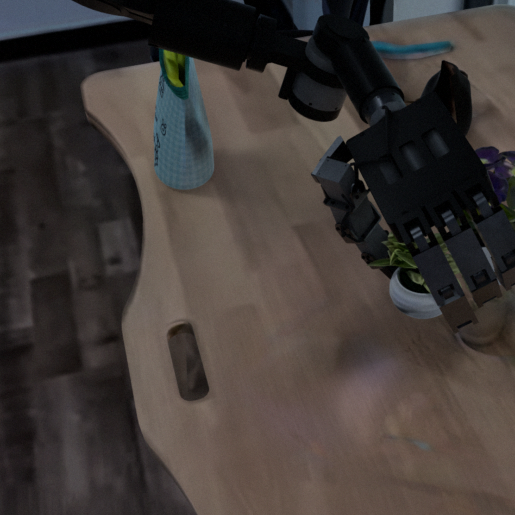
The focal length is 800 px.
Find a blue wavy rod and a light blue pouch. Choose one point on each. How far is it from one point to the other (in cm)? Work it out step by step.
Blue wavy rod: pixel (382, 50), depth ≈ 134.7 cm
Light blue pouch: pixel (171, 127), depth ≈ 101.7 cm
Offset in the image plane ≈ 36.4 cm
Depth offset = 134.7 − 101.7 = 33.0 cm
Distance = √(offset in the image plane² + depth offset²) = √(36.4² + 33.0²) = 49.1 cm
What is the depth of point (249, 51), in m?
0.894
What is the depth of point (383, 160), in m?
0.769
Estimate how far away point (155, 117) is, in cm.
107.1
